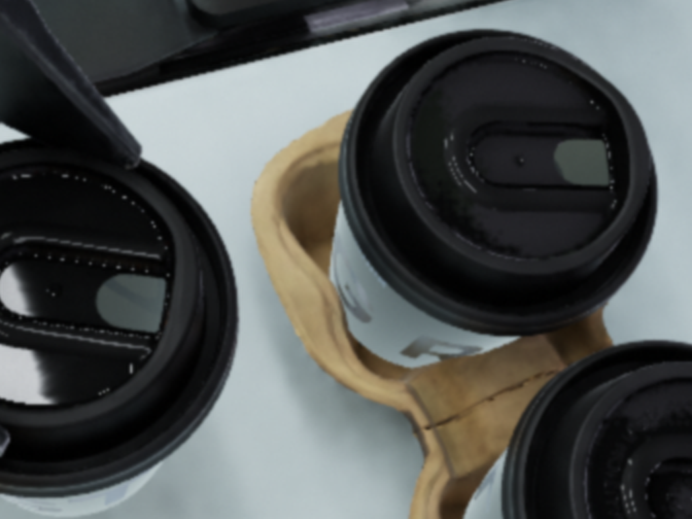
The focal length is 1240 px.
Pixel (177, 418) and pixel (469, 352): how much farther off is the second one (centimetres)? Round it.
10 cm
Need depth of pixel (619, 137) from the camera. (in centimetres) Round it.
34 cm
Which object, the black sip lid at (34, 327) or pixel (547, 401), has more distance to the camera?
pixel (547, 401)
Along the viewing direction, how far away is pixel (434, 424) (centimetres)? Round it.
39 cm
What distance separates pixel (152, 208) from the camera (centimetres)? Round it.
29 cm
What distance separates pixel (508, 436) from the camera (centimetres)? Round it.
38 cm
